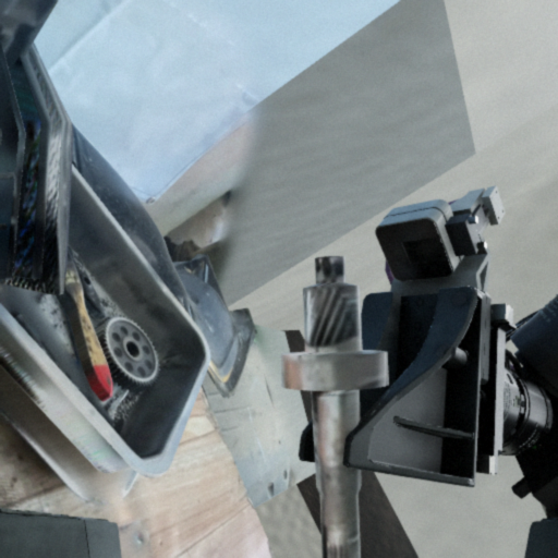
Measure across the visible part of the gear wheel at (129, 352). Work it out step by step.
Real size ~ 7.3 cm
Edges: (116, 315), (143, 391)
Size in the image = sqrt((143 - 116)**2 + (391 - 315)**2) = 81 px
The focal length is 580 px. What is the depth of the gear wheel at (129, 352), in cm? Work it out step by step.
Distance = focal length * real size / size in the image = 580 * 7.3 / 81 = 52.3 cm
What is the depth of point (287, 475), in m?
1.04
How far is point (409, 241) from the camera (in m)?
0.36
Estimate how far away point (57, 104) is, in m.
0.27
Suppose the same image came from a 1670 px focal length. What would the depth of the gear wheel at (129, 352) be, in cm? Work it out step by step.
Distance = focal length * real size / size in the image = 1670 * 7.3 / 81 = 150.5 cm
